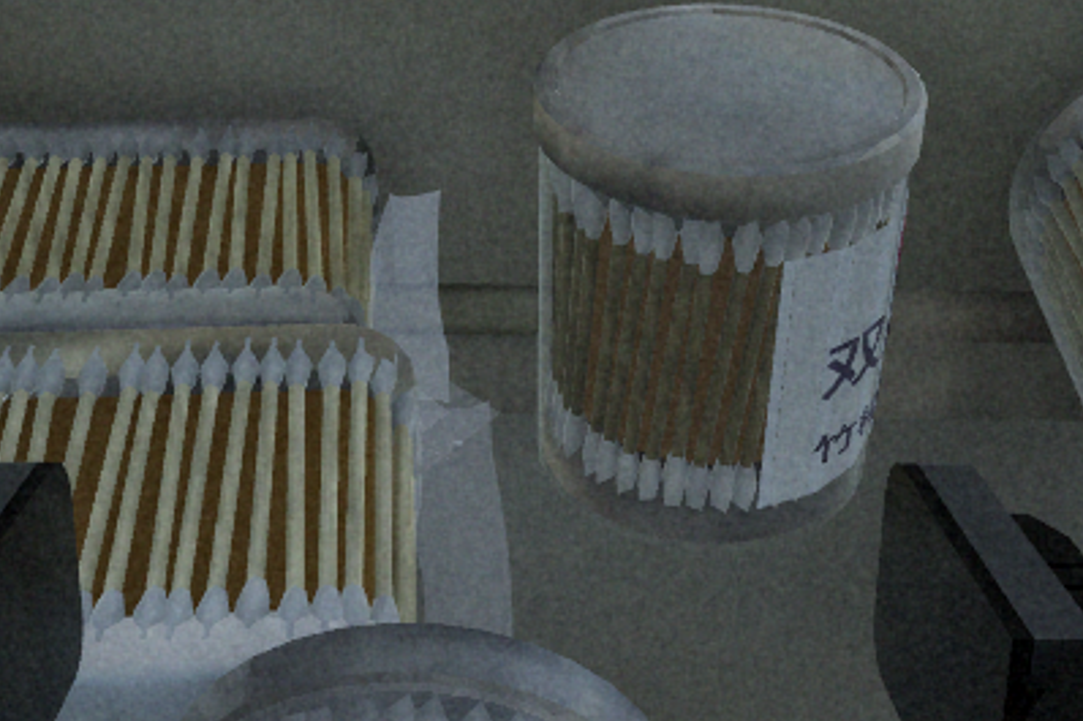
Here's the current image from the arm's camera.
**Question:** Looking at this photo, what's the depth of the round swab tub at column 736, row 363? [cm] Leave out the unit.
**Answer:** 23.9

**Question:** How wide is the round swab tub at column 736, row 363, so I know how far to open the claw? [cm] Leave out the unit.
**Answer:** 5.6

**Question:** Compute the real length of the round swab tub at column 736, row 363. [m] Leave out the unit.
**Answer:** 0.089

